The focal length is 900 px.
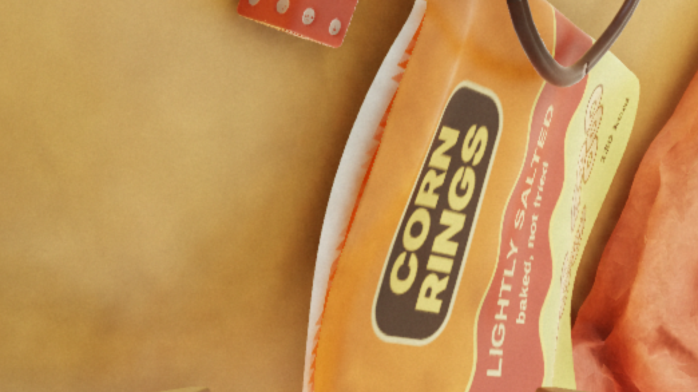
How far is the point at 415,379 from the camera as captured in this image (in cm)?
20.4

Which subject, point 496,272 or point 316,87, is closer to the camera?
point 316,87

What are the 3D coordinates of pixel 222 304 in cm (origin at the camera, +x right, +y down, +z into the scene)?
(-2.6, 2.2, 18.7)

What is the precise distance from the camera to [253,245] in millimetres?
187

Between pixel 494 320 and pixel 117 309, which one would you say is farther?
pixel 494 320

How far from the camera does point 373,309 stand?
197 millimetres

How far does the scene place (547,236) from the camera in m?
0.236

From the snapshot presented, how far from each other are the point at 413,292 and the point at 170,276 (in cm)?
5.7

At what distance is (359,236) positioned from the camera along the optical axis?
7.31 inches

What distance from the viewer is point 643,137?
0.315 metres

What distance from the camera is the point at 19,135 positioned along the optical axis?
0.140 meters

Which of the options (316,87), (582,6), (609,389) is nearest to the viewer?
(316,87)

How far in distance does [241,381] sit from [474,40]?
3.56 inches

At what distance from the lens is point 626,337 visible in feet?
0.974

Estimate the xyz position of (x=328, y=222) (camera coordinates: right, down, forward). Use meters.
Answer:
(-0.004, 0.005, 0.180)

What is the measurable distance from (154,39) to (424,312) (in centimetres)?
9.0

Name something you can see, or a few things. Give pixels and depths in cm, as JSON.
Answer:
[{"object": "dark cord", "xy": [520, 2], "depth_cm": 17.5}, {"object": "red die", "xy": [280, 3], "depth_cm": 15.6}]

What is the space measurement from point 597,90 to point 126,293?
0.470ft
